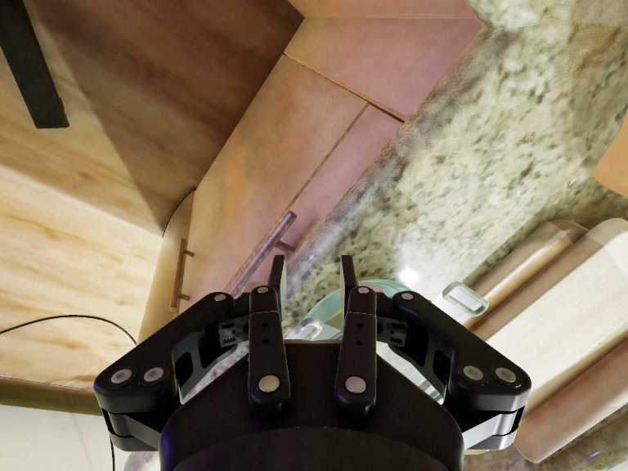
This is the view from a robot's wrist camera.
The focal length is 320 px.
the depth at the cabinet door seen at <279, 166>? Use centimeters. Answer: 48.9 cm
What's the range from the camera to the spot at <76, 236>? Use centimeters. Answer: 106.1 cm
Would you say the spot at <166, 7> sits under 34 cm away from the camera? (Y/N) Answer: N
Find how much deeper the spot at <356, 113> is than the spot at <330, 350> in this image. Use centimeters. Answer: 25.1 cm
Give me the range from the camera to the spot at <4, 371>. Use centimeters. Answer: 129.3 cm
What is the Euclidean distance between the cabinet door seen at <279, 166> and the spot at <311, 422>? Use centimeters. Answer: 43.3 cm
